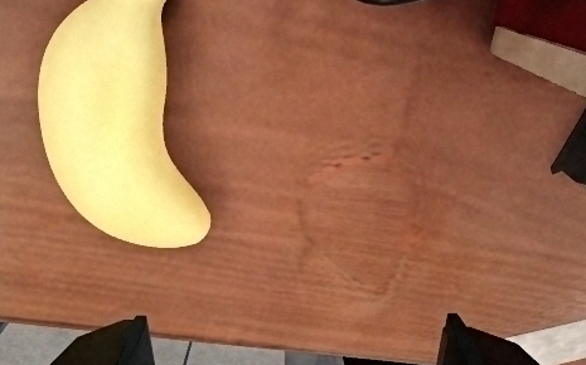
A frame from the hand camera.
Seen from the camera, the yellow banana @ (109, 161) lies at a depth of 12.3 cm.
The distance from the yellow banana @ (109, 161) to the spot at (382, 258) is 10.9 cm.
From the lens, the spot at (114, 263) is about 17.6 cm away.
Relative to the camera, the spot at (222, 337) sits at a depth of 19.6 cm.
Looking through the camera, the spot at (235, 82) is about 14.4 cm away.
